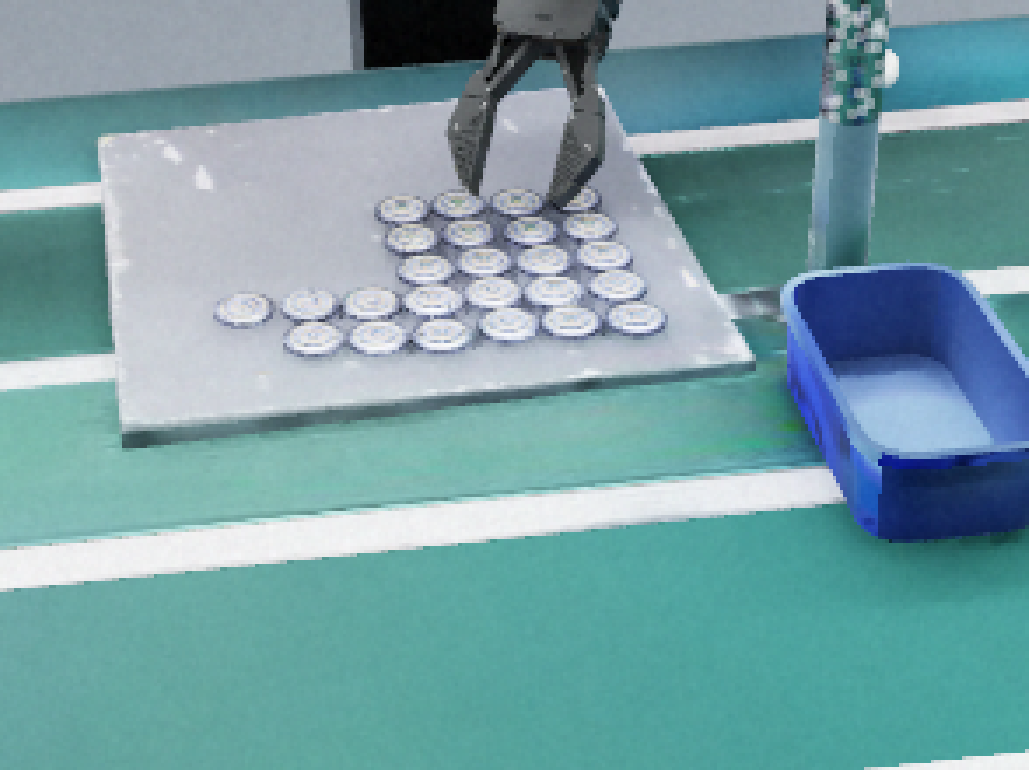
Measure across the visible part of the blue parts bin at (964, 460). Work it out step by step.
Physical size ~ 14.5 cm
Opposite edges: (819, 447), (1018, 348)
Size in the image = sqrt((1018 - 819)**2 + (447 - 348)**2) = 222 px
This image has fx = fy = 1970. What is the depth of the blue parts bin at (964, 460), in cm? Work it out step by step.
Distance from the camera = focal length * physical size / size in the image = 1970 * 14.5 / 222 = 128.7 cm
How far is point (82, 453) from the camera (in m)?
1.386
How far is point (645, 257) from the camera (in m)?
1.564
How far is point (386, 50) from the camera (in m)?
2.031
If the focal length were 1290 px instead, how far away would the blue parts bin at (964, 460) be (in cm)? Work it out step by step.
Distance from the camera = focal length * physical size / size in the image = 1290 * 14.5 / 222 = 84.3 cm
